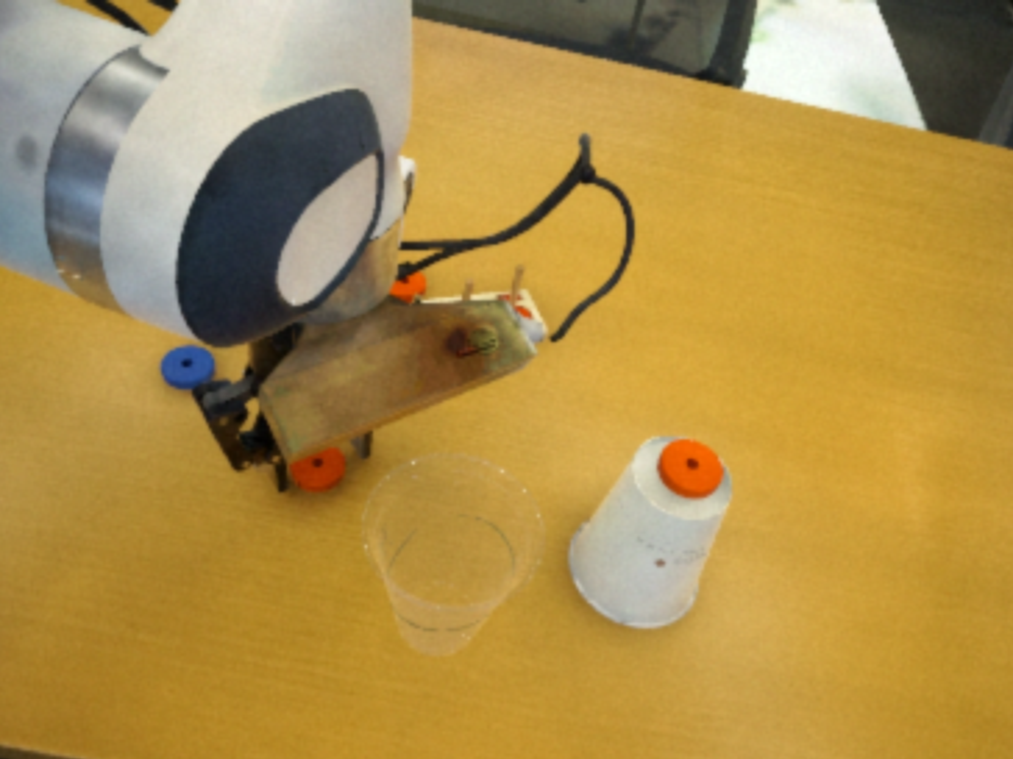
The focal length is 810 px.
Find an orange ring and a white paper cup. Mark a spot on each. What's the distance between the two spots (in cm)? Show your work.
Orange ring: pixel (680, 465), depth ≈ 45.9 cm
White paper cup: pixel (669, 537), depth ≈ 46.1 cm
Offset across the image ≈ 4.2 cm
Depth offset = 46.1 - 45.9 = 0.2 cm
Straight-line distance = √(offset across the image² + depth offset²) = √(4.2² + 0.2²) = 4.2 cm
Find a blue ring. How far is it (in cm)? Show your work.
Pixel: (176, 365)
Opposite edges: (162, 366), (217, 366)
Size in the image = 217 - 162 = 55 px
True size ≈ 3.8 cm
Distance from the camera = focal length · true size / size in the image = 810 · 3.8 / 55 = 56.0 cm
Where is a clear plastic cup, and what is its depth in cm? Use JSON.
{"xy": [446, 571], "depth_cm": 51.1}
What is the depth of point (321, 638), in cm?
48.3
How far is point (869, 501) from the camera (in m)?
0.62
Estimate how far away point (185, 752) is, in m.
0.43
